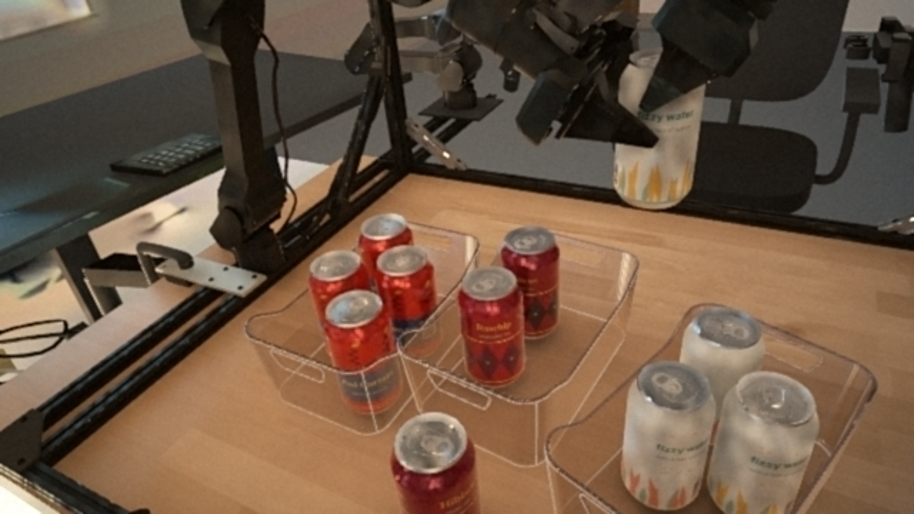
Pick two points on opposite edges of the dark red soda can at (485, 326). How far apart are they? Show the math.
Real size ≈ 6.3 cm
Opposite edges: (461, 328), (524, 325)
Size in the image = √((524 - 461)² + (328 - 325)²) = 63 px
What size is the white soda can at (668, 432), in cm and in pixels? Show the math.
Real size ≈ 12.5 cm
Opposite edges: (661, 509), (675, 361)
Size in the image = √((675 - 661)² + (509 - 361)²) = 149 px
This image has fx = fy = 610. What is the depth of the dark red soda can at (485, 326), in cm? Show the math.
Depth = focal length × real size / size in the image = 610 × 6.3 / 63 = 61.0 cm
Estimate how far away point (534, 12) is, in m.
0.487
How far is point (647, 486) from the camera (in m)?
0.501
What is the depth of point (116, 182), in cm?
114.3
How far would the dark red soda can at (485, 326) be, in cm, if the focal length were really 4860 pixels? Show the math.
Depth = focal length × real size / size in the image = 4860 × 6.3 / 63 = 486.0 cm
